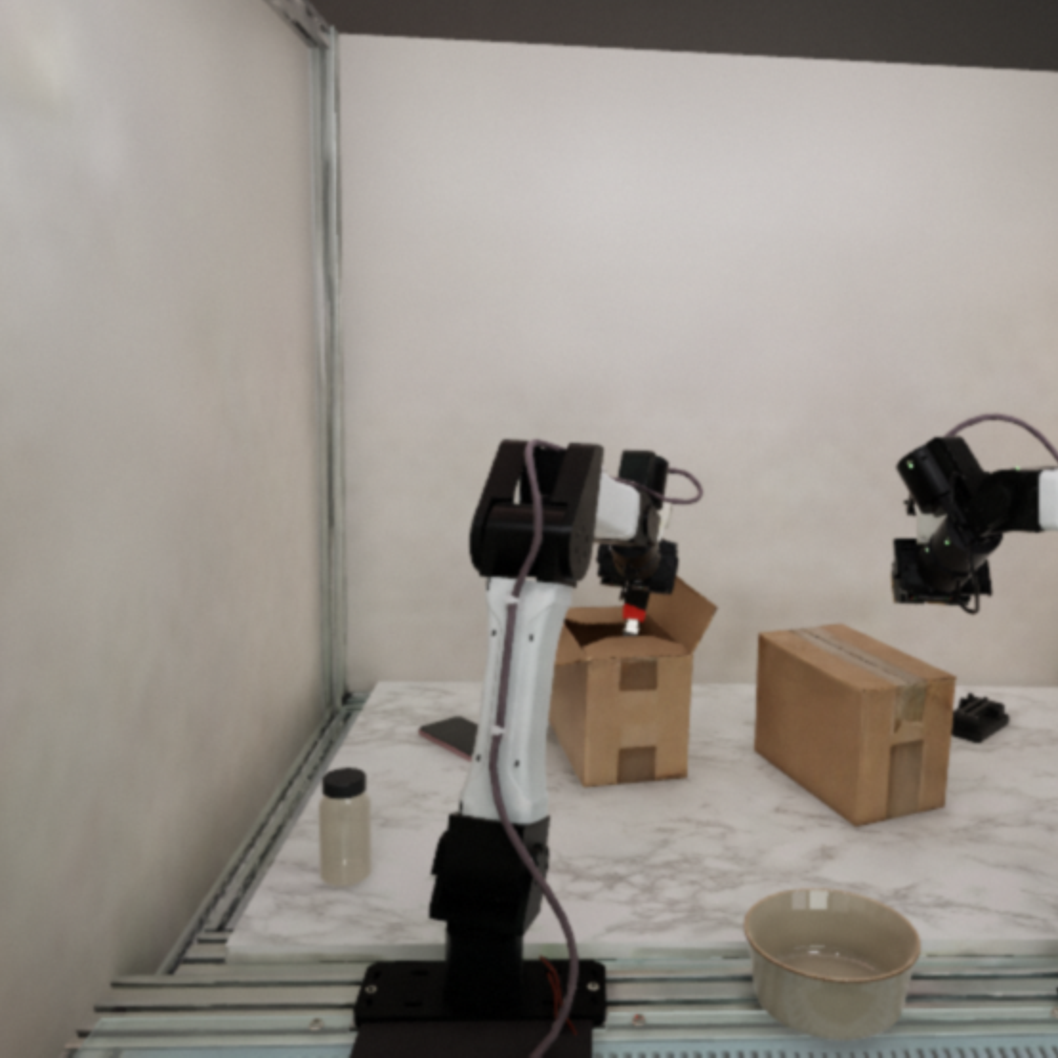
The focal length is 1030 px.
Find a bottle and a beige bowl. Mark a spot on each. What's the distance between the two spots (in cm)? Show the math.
Bottle: at (337, 856), depth: about 100.8 cm
Beige bowl: at (843, 942), depth: about 92.1 cm
Offset across the image: about 48.2 cm
Depth offset = 100.8 - 92.1 = 8.7 cm
Straight-line distance = sqrt(offset across the image^2 + depth offset^2) = sqrt(48.2^2 + 8.7^2) = 49.0 cm
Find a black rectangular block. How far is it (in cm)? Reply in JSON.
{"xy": [982, 720], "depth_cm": 149.4}
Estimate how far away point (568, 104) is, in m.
1.485
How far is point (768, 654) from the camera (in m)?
1.331
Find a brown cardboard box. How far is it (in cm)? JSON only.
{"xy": [888, 741], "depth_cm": 117.7}
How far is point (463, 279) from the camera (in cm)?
151.8
